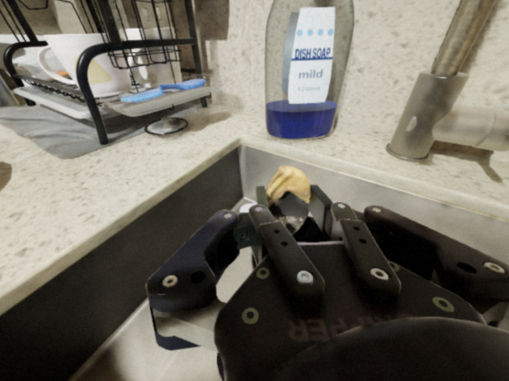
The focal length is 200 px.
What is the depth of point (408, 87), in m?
0.296
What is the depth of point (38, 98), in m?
0.399
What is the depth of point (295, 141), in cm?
34.2
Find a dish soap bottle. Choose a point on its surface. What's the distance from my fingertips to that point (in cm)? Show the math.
Where the fingertips would meet: pixel (286, 196), depth ≈ 16.8 cm
Dish soap bottle: pixel (314, 32), depth ≈ 25.8 cm
Forward = object depth - fingertip depth = 25.8 - 16.8 = 9.0 cm
Right of the fingertips ≈ 5.3 cm
Down from the fingertips ≈ -19.9 cm
Straight-line distance = √(forward² + right² + down²) = √(9.0² + 5.3² + (-19.9)²) = 22.5 cm
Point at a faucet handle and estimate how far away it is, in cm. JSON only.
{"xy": [508, 130], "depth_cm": 22.2}
